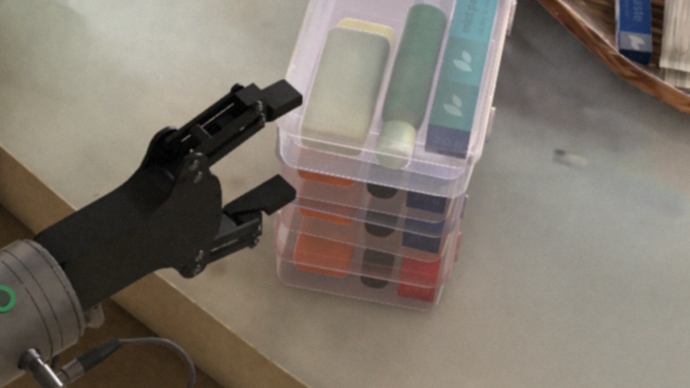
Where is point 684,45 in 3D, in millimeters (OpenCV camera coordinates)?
(223, -98, 1218)

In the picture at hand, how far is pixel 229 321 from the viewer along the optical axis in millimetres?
1110

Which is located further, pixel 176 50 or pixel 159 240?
pixel 176 50

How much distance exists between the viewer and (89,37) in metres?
1.25

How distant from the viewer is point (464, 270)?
114.7cm

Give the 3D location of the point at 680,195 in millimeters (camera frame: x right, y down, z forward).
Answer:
(218, 1, 1200)

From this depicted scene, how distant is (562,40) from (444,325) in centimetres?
26.2

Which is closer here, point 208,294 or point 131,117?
point 208,294

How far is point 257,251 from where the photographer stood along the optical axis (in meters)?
1.15

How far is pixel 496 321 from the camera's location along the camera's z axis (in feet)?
3.69

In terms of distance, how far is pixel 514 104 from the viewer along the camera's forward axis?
124.1cm

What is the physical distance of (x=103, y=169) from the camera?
3.866 ft

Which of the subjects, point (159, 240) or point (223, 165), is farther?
point (223, 165)

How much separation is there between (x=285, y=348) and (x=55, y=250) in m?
0.25

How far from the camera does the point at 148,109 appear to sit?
47.79 inches

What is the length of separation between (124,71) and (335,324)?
245 mm

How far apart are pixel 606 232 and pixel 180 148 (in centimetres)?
36.7
